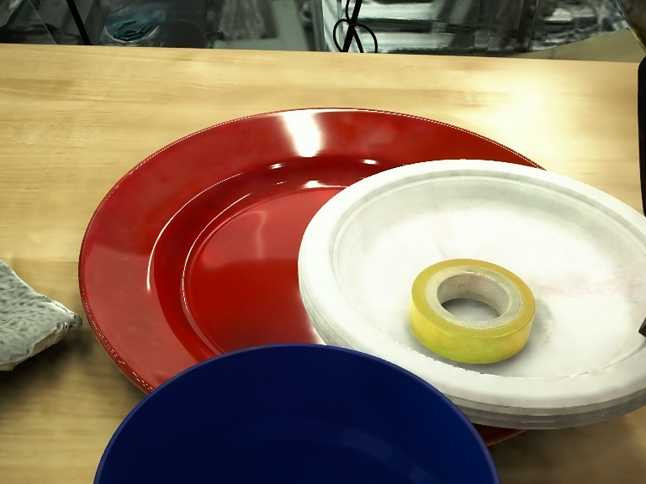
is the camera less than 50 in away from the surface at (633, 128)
Yes.
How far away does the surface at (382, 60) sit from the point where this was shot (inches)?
26.5 in.
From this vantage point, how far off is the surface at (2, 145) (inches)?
22.5 in.
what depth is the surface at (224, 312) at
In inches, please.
18.2 in.
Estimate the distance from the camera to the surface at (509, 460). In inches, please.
15.9 in.
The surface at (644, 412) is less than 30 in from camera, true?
Yes.
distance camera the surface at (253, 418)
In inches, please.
10.0 in.
